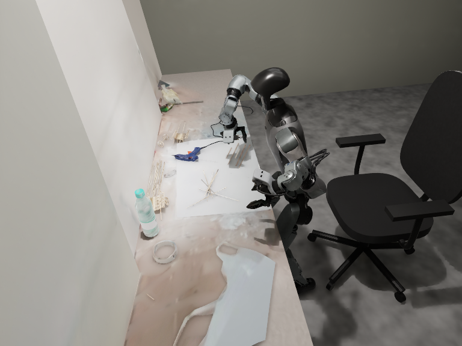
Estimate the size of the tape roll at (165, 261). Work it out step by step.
Physical size ~ 9.1 cm
Opposite edges: (152, 251), (177, 251)
Apparent size = 177 - 152 = 25 px
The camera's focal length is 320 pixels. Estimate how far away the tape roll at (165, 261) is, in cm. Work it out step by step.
Distance = focal length * physical size / apparent size = 320 * 9.1 / 25 = 116.5 cm
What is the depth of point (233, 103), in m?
1.36
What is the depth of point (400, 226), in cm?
154.6
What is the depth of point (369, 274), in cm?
188.9
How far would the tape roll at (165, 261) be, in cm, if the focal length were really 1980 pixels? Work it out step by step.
Distance = focal length * physical size / apparent size = 1980 * 9.1 / 25 = 720.7 cm
